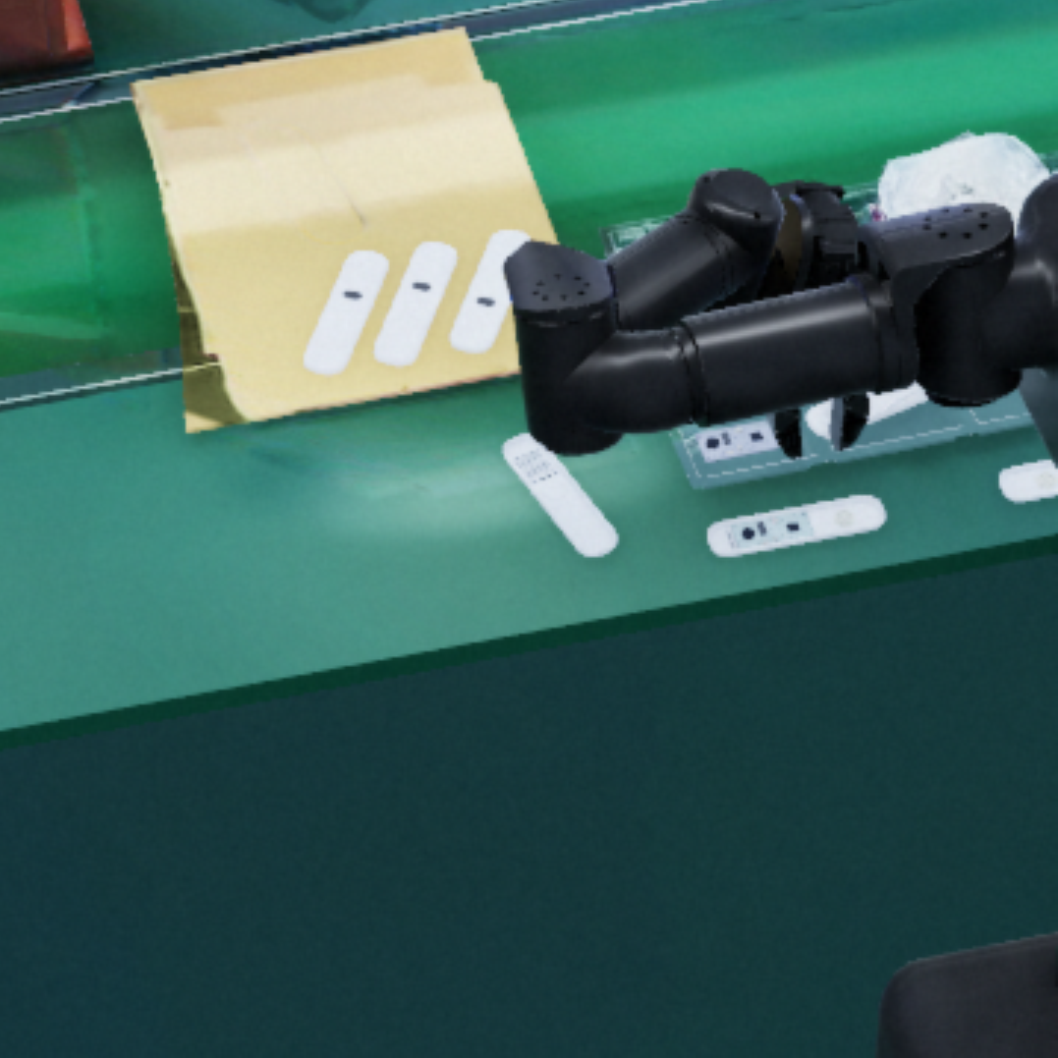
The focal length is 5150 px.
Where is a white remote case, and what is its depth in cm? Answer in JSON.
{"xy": [864, 514], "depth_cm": 433.9}
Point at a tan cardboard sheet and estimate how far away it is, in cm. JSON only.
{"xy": [361, 139], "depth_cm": 465.4}
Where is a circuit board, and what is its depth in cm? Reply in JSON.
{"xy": [758, 434], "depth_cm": 440.4}
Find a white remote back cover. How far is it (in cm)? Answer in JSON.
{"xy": [440, 260], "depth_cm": 453.5}
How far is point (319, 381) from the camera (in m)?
4.45
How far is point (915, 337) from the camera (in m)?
3.88
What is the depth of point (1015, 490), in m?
4.35
